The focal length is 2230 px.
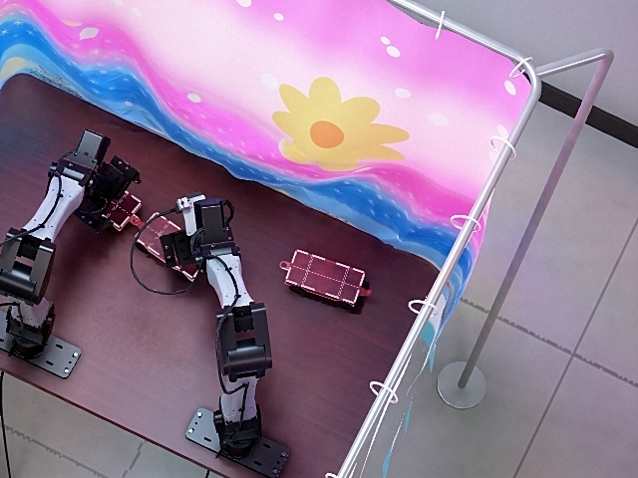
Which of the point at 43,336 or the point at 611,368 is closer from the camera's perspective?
the point at 43,336

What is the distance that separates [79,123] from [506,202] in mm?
1292

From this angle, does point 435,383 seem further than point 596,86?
Yes

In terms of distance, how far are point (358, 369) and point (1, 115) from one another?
3.018 ft

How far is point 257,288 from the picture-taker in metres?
4.553

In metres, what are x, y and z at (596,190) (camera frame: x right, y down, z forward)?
(0.690, -0.120, 5.549)

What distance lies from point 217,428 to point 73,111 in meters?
0.801

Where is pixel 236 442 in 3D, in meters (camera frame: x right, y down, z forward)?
(-0.160, 0.396, 4.338)

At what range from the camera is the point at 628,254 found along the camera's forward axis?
5486 mm

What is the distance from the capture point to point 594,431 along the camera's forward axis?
5289 millimetres

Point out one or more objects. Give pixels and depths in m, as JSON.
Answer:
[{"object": "red toy carriage", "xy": [321, 276], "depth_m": 4.528}]

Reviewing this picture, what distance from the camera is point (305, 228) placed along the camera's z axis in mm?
4617

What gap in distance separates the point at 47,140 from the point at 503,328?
51.81 inches

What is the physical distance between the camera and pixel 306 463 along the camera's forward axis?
441.1 centimetres

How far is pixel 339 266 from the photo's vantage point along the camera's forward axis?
14.898 ft

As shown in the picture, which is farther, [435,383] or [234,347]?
[435,383]

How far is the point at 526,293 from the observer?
541.8 centimetres

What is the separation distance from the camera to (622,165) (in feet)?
18.320
